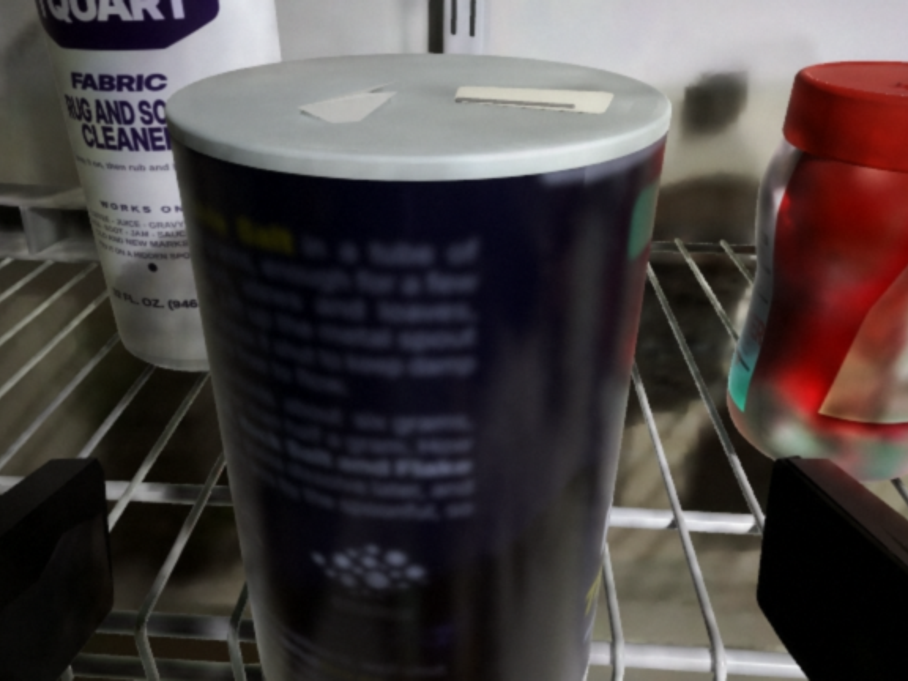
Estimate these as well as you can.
Relative to the camera, the bracket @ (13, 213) sits at a depth of 17.3 in.
The separation between the fingertips and the red lidded jar @ (818, 364) measures 6.3 in.
In its own frame, the gripper should go toward the bracket by 9.9 in left and 0.7 in up.
The approach-axis offset between the TCP and the spot at (654, 153) is 0.5 in.
